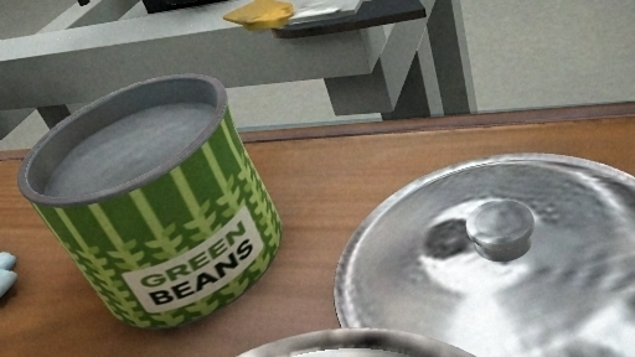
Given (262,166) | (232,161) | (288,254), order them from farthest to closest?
(262,166), (288,254), (232,161)

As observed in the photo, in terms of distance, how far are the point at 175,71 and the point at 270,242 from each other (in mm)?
236

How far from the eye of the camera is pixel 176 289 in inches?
7.05

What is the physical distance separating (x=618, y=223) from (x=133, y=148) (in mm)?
140

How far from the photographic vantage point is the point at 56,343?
0.649 ft

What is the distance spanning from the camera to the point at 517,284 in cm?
15.5

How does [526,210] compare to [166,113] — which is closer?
[526,210]

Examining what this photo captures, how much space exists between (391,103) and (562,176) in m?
0.216

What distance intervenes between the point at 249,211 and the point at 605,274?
0.097m

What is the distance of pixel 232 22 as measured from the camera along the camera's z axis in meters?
0.372

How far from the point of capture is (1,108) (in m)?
0.479

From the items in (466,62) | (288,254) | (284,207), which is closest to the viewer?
(288,254)

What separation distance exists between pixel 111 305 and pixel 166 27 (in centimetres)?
25.0

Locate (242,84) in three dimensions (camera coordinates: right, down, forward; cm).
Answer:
(-4.7, -5.9, 39.3)

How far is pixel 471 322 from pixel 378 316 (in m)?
0.025

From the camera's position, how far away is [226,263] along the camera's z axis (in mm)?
183

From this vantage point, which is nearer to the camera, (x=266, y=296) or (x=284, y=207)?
(x=266, y=296)

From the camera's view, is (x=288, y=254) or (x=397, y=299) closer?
(x=397, y=299)

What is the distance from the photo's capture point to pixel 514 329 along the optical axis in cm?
14.6

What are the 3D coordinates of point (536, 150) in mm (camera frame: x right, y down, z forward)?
(72, -9, 206)

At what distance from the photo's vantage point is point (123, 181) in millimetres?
179

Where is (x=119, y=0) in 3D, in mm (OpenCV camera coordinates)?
(-214, -192, 678)

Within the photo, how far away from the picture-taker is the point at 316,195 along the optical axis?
22.0 cm
